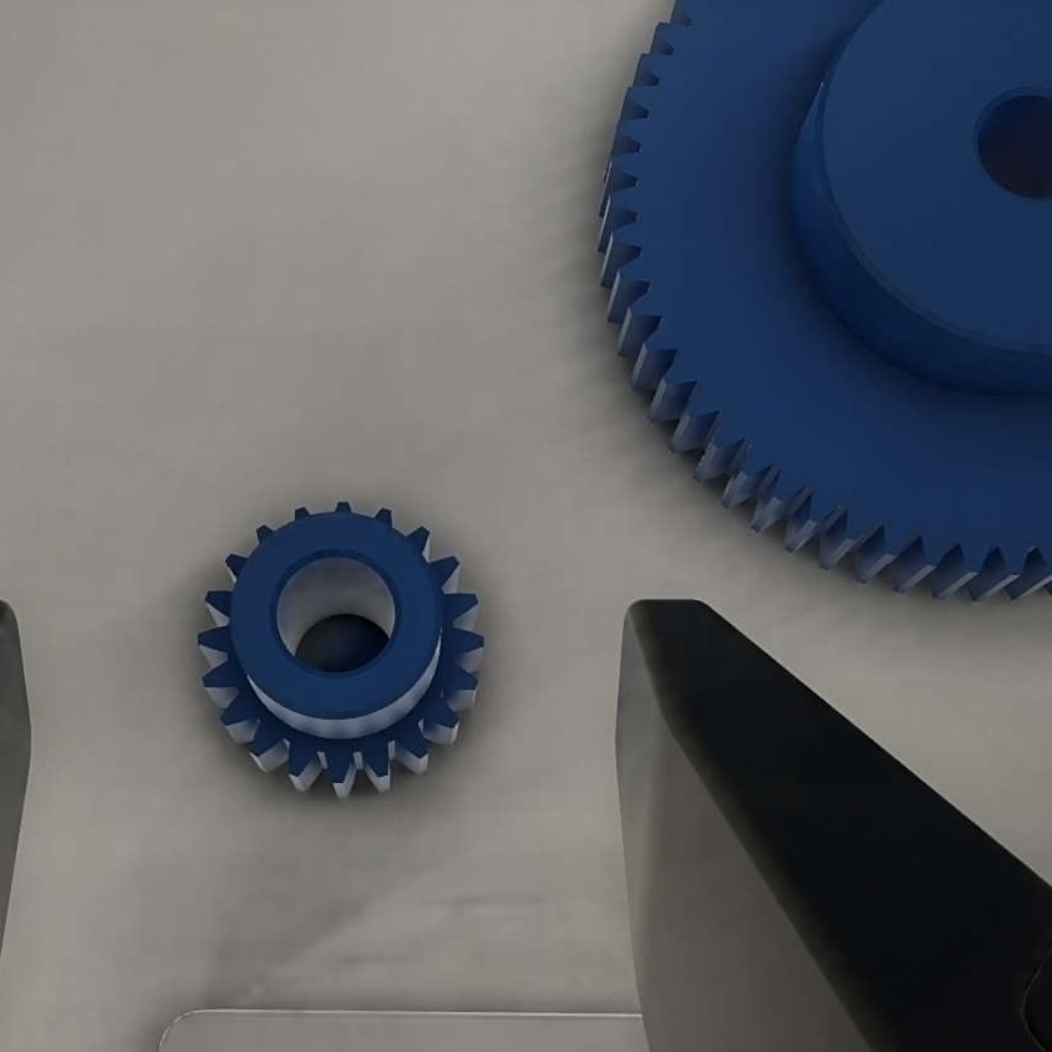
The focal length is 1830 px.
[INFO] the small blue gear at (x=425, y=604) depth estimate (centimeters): 13.2
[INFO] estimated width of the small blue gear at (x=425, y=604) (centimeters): 2.2
